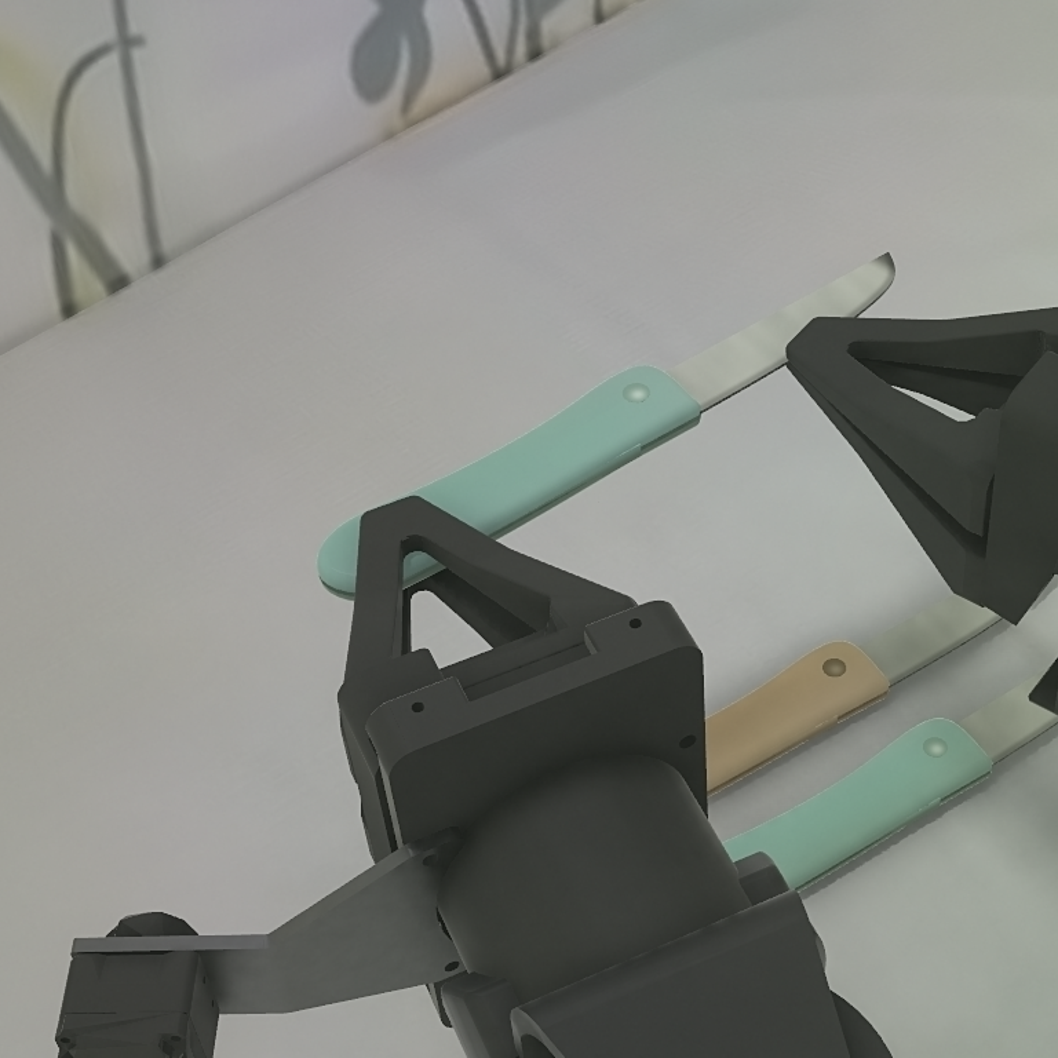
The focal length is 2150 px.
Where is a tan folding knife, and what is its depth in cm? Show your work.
Location: (835, 683)
Opposite edges: (820, 646), (857, 711)
Size in the image = √((857 − 820)² + (711 − 646)²) = 75 px
Actual size ≈ 2.2 cm
Distance from the camera = focal length × actual size / size in the image = 2150 × 2.2 / 75 = 63.1 cm
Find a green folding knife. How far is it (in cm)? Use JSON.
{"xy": [639, 405], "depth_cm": 52.0}
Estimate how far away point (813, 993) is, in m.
0.38
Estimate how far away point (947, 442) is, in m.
0.49
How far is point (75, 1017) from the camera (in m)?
0.41
